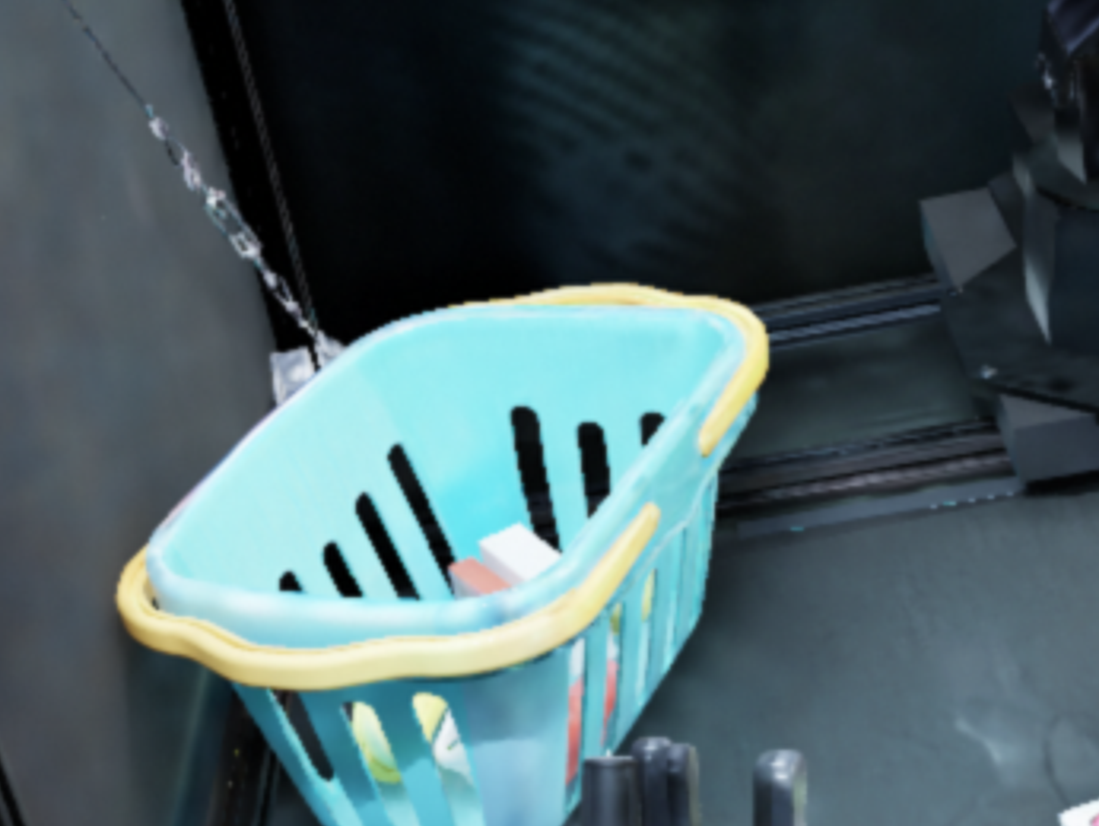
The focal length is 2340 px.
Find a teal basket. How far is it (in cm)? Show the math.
Location: (468, 478)
Endpoints: (278, 755), (732, 301)
Span in the image = sqrt((732 - 278)**2 + (755 - 301)**2) = 642 px
Actual span ~ 26.1 cm
Depth = focal length * actual span / span in the image = 2340 * 26.1 / 642 = 95.1 cm
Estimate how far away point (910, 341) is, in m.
1.197
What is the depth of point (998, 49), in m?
1.231
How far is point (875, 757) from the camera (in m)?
0.891
